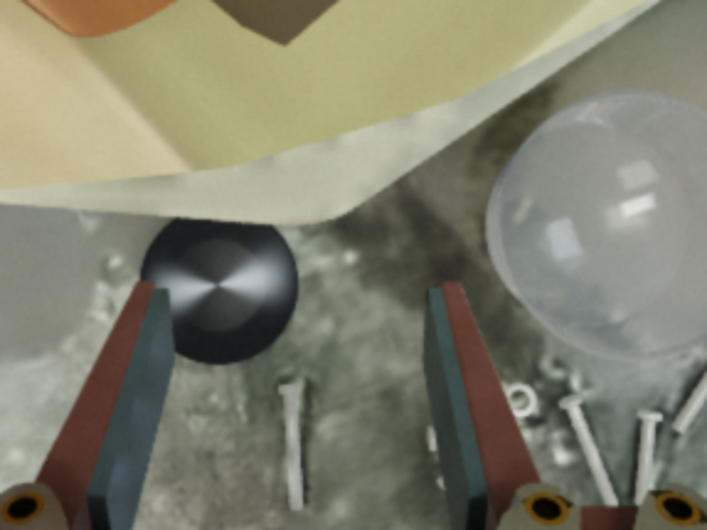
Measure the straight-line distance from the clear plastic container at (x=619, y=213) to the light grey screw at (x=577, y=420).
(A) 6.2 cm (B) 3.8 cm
A
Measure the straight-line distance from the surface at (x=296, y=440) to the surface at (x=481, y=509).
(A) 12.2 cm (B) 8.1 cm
A
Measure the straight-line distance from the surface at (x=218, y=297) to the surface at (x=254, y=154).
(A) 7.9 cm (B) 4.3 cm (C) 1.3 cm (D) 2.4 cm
B
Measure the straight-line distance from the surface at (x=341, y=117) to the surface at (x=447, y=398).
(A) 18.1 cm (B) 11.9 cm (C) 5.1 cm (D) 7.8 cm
B
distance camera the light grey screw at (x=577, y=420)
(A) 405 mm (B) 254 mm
B
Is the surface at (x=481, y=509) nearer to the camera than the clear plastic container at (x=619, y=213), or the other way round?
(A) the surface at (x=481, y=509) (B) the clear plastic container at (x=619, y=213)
A
